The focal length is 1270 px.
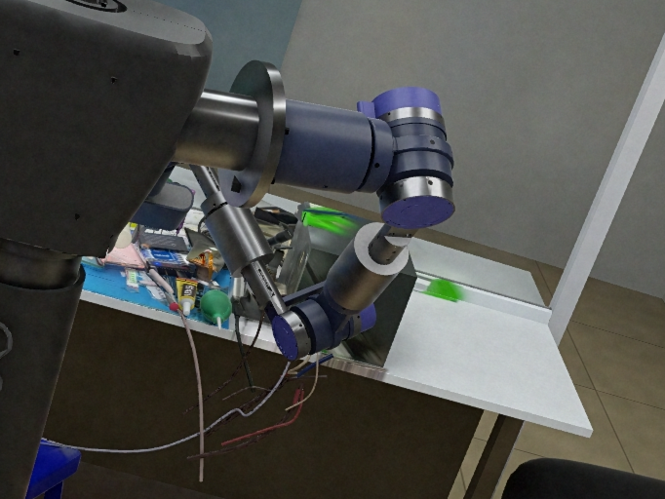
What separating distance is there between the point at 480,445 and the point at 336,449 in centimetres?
83.7

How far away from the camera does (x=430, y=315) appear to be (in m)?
2.51

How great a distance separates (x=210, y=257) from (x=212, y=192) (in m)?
0.36

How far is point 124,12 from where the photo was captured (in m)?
1.41

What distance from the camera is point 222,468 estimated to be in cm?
298.0

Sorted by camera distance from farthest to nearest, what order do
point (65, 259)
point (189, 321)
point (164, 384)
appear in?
1. point (164, 384)
2. point (189, 321)
3. point (65, 259)

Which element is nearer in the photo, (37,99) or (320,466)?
(37,99)

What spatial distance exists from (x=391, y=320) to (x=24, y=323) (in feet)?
2.75

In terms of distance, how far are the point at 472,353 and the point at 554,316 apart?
338 mm

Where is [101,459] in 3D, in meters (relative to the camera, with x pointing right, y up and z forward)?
(-0.538, -0.490, 2.964)

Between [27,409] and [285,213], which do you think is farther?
[285,213]

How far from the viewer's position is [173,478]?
298.7 cm

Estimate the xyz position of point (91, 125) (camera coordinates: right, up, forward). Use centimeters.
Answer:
(-25.9, 13.4, 136.9)

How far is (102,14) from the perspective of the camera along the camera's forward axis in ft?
4.50

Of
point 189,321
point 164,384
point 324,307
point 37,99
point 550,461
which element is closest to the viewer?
point 37,99

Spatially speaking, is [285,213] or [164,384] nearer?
[285,213]

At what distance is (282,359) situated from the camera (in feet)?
9.45

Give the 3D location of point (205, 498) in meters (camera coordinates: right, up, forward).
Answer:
(-0.299, -0.587, 2.985)

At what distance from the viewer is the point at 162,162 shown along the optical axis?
55.77 inches

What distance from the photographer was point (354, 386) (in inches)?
114.58

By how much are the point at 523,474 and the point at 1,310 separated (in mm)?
1284

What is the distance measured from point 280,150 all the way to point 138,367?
1540mm

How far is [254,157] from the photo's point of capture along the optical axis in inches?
57.74
